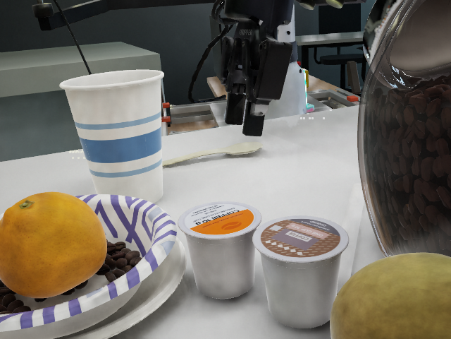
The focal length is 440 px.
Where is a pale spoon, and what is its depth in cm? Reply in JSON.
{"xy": [250, 147], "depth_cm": 53.8}
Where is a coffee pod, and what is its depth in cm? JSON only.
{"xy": [218, 241], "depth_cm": 24.5}
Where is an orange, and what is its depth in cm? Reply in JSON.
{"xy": [42, 261], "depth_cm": 24.4}
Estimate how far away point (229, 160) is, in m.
0.509
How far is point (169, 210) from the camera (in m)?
0.390
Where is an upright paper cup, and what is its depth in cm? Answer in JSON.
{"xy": [124, 128], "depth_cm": 36.4}
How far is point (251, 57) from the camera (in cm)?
47.5
